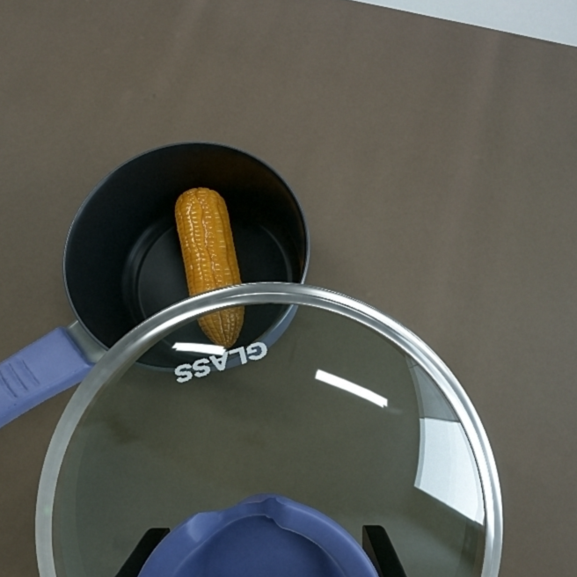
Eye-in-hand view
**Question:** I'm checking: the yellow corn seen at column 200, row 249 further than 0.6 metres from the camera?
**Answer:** no

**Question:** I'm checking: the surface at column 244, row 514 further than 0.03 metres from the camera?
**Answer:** yes

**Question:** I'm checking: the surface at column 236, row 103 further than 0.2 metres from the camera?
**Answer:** yes

